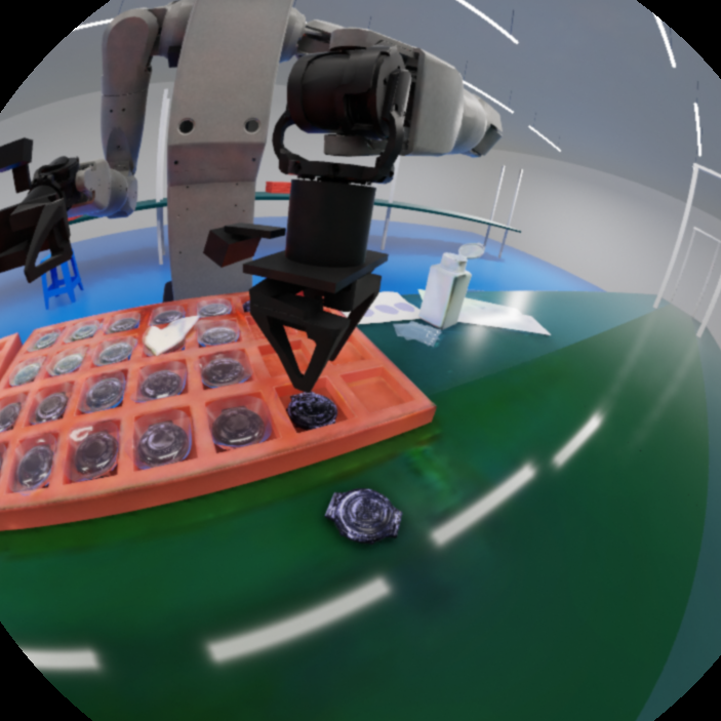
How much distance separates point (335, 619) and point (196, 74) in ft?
2.36

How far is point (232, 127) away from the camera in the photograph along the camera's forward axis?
41.0 cm

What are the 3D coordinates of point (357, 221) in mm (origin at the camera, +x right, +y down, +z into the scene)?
(-2, -86, 180)

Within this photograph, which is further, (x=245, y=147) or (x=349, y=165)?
(x=245, y=147)

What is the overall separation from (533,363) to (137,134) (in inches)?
38.43

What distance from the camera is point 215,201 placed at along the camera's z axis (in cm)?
52.2

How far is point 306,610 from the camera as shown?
0.15 meters

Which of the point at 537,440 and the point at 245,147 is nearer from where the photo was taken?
the point at 537,440

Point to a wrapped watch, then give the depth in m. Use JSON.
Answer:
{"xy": [161, 433], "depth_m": 0.221}

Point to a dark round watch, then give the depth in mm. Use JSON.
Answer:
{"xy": [358, 515], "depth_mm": 207}

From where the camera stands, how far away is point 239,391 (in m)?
0.28

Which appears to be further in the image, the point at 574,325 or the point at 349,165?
the point at 574,325

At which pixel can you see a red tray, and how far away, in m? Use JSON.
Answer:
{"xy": [379, 405], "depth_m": 0.319}

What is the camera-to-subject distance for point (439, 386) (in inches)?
15.01

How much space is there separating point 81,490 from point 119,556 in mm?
57

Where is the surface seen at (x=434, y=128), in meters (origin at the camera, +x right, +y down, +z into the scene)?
(0.057, -0.186, 0.196)

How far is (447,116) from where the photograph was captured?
200 mm

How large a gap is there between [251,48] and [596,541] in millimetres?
842

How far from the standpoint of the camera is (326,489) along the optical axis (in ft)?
0.78

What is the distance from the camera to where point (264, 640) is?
0.421ft
